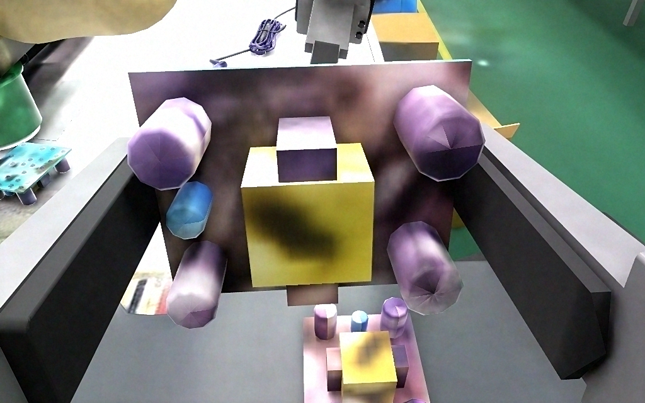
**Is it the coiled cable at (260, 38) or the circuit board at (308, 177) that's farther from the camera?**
coiled cable

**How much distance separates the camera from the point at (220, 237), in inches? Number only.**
3.2

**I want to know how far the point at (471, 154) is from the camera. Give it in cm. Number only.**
6.1

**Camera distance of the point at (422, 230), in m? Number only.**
0.079

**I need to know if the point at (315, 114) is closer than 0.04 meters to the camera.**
no

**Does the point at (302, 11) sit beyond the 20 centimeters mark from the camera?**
yes

